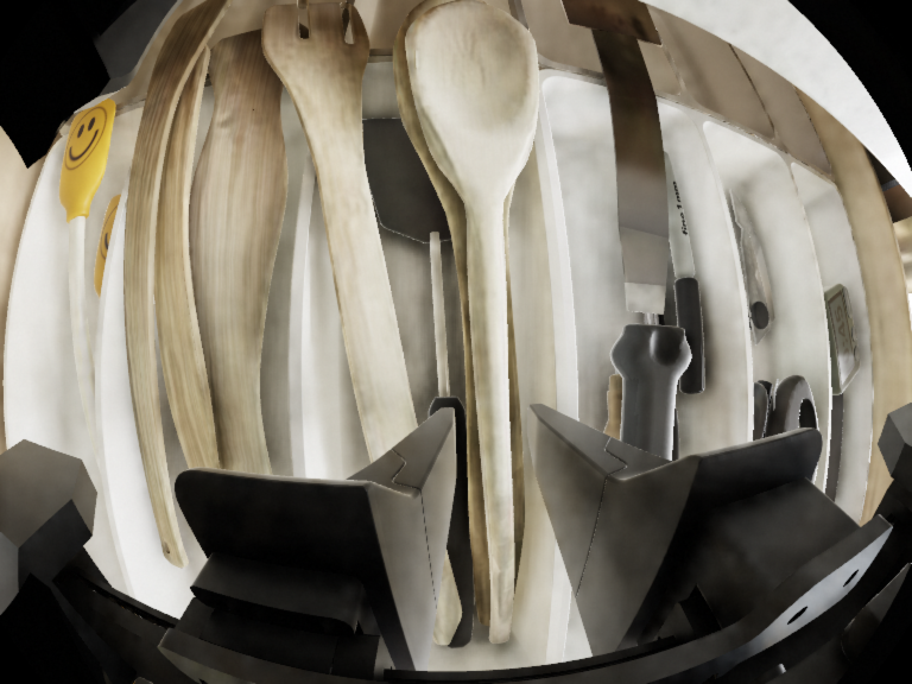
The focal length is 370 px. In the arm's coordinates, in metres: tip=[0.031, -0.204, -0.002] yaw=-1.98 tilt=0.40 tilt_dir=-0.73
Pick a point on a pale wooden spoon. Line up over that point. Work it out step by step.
Pale wooden spoon: pixel (486, 152)
Going straight down, the gripper lands at: (486, 420)
Gap right in the picture ≈ 0.002 m
Gap up in the picture ≈ 0.087 m
Picture right, in the arm's axes = (cos(yaw), sin(yaw)) = (cos(-1.98), sin(-1.98)) = (-0.398, -0.917)
Picture up, in the arm's axes = (-sin(yaw), cos(yaw)) = (0.917, -0.398)
Move = gap right * picture right + gap up * picture up = 0.002 * (-0.398, -0.917) + 0.087 * (0.917, -0.398) = (0.079, -0.036) m
Target = tip + move = (0.031, -0.204) + (0.079, -0.036) = (0.110, -0.240) m
Length of the move = sqrt(0.079^2 + (-0.036)^2) = 0.087 m
Already lined up (within 0.02 m)? 0.087 >= 0.02, so no
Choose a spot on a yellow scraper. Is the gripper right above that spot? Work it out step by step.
Yellow scraper: pixel (86, 151)
Going straight down, the gripper lands at: (486, 420)
Gap right in the picture ≈ -0.196 m
Gap up in the picture ≈ 0.128 m
Picture right, in the arm's axes = (cos(yaw), sin(yaw)) = (cos(-1.98), sin(-1.98)) = (-0.398, -0.917)
Picture up, in the arm's axes = (-sin(yaw), cos(yaw)) = (0.917, -0.398)
Move = gap right * picture right + gap up * picture up = -0.196 * (-0.398, -0.917) + 0.128 * (0.917, -0.398) = (0.195, 0.129) m
Target = tip + move = (0.031, -0.204) + (0.195, 0.129) = (0.226, -0.075) m
Length of the move = sqrt(0.195^2 + 0.129^2) = 0.234 m
Lined up (within 0.02 m)? 0.234 >= 0.02, so no
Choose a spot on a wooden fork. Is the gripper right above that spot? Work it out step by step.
Wooden fork: pixel (354, 240)
Going straight down, the gripper lands at: (486, 420)
Gap right in the picture ≈ -0.042 m
Gap up in the picture ≈ 0.060 m
Picture right, in the arm's axes = (cos(yaw), sin(yaw)) = (cos(-1.98), sin(-1.98)) = (-0.398, -0.917)
Picture up, in the arm's axes = (-sin(yaw), cos(yaw)) = (0.917, -0.398)
Move = gap right * picture right + gap up * picture up = -0.042 * (-0.398, -0.917) + 0.060 * (0.917, -0.398) = (0.072, 0.015) m
Target = tip + move = (0.031, -0.204) + (0.072, 0.015) = (0.103, -0.189) m
Length of the move = sqrt(0.072^2 + 0.015^2) = 0.074 m
Lined up (within 0.02 m)? 0.074 >= 0.02, so no
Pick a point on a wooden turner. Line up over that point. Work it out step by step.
Wooden turner: pixel (202, 26)
Going straight down, the gripper lands at: (486, 420)
Gap right in the picture ≈ -0.128 m
Gap up in the picture ≈ 0.180 m
Picture right, in the arm's axes = (cos(yaw), sin(yaw)) = (cos(-1.98), sin(-1.98)) = (-0.398, -0.917)
Picture up, in the arm's axes = (-sin(yaw), cos(yaw)) = (0.917, -0.398)
Move = gap right * picture right + gap up * picture up = -0.128 * (-0.398, -0.917) + 0.180 * (0.917, -0.398) = (0.216, 0.046) m
Target = tip + move = (0.031, -0.204) + (0.216, 0.046) = (0.247, -0.158) m
Length of the move = sqrt(0.216^2 + 0.046^2) = 0.221 m
Already lined up (within 0.02 m)? 0.221 >= 0.02, so no
